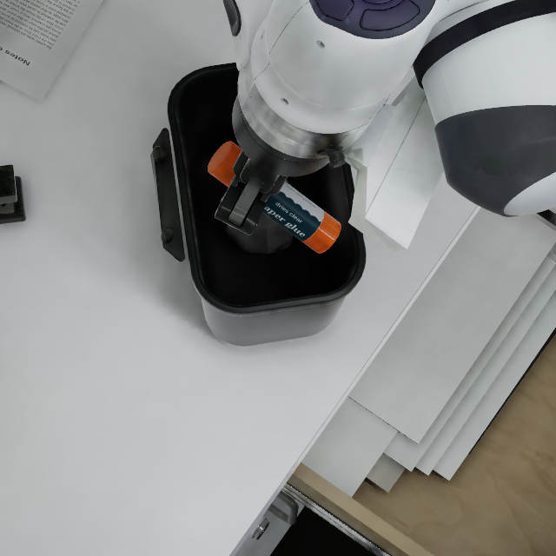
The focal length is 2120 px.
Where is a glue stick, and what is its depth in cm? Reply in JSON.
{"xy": [313, 232], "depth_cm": 149.1}
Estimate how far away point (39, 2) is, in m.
1.761
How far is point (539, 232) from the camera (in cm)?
185.2
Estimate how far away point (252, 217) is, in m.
1.382
